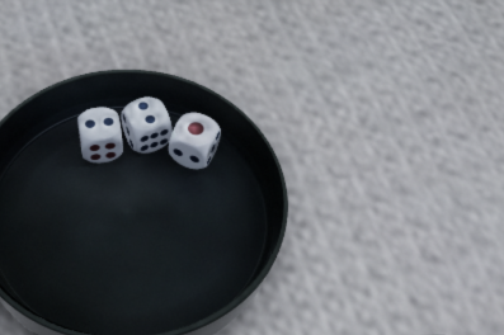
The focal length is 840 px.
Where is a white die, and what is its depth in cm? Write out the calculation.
Location: (191, 131)
Opposite edges: (182, 164), (206, 115)
Span in pixels = √((206 − 182)² + (164 − 115)²) = 55 px
True span ≈ 1.5 cm
Distance from the camera = focal length × true span / span in pixels = 840 × 1.5 / 55 = 22.9 cm
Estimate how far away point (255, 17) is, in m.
0.27
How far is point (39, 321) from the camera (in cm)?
19.3
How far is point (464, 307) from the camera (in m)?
0.22
